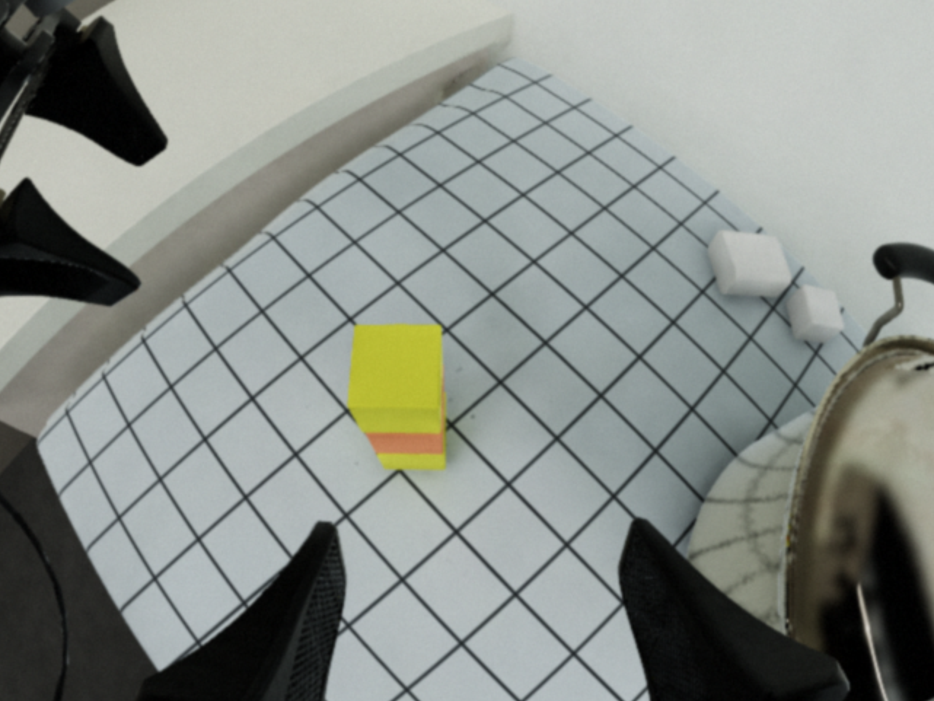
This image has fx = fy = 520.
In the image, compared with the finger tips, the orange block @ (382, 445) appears higher.
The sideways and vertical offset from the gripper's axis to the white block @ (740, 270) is 7.2 in right and 1.4 in up.
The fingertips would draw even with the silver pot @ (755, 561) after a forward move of 1.2 in.
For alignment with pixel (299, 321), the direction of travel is left.
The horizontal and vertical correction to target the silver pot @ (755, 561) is 4.6 in right and 1.9 in down.
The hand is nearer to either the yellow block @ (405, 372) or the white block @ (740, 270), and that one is the yellow block.
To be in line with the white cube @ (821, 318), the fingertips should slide 9.6 in right.
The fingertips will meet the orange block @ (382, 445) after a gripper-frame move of 1.6 in left, 1.3 in down and 4.0 in forward.
